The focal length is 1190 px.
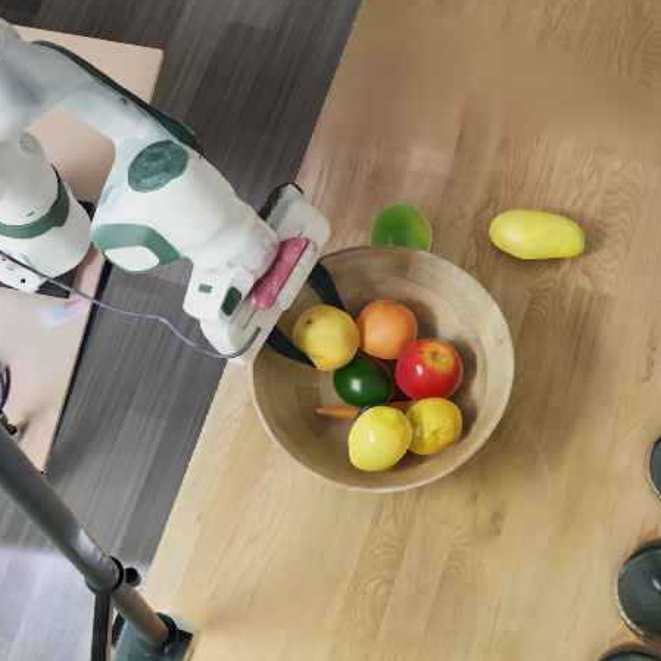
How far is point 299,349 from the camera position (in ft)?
4.791

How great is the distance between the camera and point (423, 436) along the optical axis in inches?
55.88

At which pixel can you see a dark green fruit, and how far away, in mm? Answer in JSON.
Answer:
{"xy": [374, 383], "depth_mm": 1475}

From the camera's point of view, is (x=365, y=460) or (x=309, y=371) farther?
(x=309, y=371)

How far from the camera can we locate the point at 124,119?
1340mm

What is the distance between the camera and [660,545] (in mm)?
1466

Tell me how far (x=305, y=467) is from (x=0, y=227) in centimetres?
59.3

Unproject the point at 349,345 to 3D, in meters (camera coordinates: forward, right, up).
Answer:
(1.474, 0.023, -0.018)

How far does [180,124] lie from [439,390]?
438 mm

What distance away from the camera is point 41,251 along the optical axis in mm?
1719

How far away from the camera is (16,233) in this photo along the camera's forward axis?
1670 millimetres

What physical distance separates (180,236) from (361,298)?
33.4 cm

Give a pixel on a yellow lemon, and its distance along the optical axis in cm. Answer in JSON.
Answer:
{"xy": [387, 430], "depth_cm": 138.5}

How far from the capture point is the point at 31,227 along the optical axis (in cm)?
166.3

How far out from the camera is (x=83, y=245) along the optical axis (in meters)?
1.782

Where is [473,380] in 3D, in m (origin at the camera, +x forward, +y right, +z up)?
(1.498, 0.174, -0.062)

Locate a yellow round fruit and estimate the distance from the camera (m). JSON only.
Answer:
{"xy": [324, 327], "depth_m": 1.458}

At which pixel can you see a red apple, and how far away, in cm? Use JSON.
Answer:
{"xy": [430, 373], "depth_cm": 145.5}

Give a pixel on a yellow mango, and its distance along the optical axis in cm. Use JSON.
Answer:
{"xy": [539, 237], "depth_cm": 159.0}

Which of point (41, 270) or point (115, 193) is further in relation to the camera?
point (41, 270)

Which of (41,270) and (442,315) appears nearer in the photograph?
(442,315)

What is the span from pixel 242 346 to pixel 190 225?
0.171m
